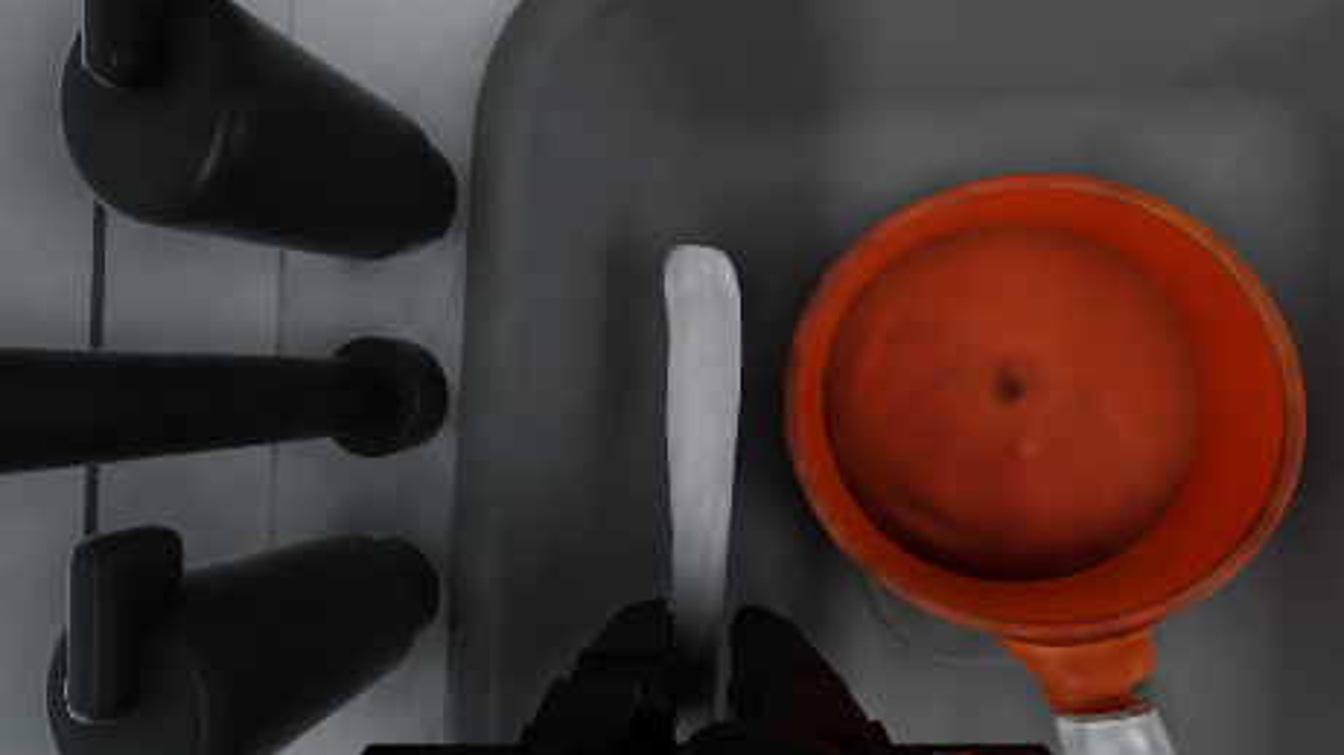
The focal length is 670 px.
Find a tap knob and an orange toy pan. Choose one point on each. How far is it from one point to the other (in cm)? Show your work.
Tap knob: at (211, 161), depth ~ 8.2 cm
Orange toy pan: at (946, 418), depth ~ 15.1 cm
Offset in the image plane ~ 12.1 cm
Depth offset = 15.1 - 8.2 = 6.9 cm
Straight-line distance = sqrt(offset in the image plane**2 + depth offset**2) = sqrt(12.1**2 + 6.9**2) = 13.9 cm
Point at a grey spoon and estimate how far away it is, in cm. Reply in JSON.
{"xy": [701, 473], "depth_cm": 12.5}
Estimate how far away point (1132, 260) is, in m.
0.141
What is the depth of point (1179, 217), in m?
0.120
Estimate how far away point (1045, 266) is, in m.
0.146
